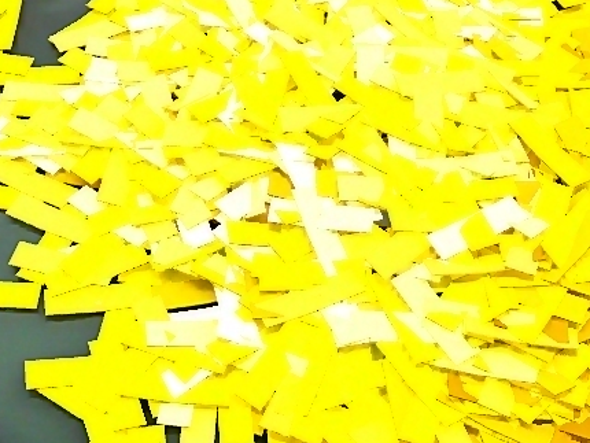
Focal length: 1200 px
I want to know how far the surface at (x=379, y=155) is from the camera. [cm] Round it.
17 cm.

How far apart are the surface at (x=170, y=244) and the surface at (x=379, y=155) in real space, point to point? [cm] Round it.
3 cm.

Next, the distance between the surface at (x=340, y=253) and the surface at (x=273, y=265). [cm] Round it.
1 cm.

What's the camera's distance to the surface at (x=273, y=265)? [cm] Round it.
16 cm.

What distance is the surface at (x=340, y=253) from the camera at? [cm] Round it.
16 cm.

Looking at this photo, what's the depth of the surface at (x=161, y=436)? [cm] Round it.
14 cm.

How far away from the viewer does the surface at (x=52, y=316) sit? [cm] Round it.
16 cm.

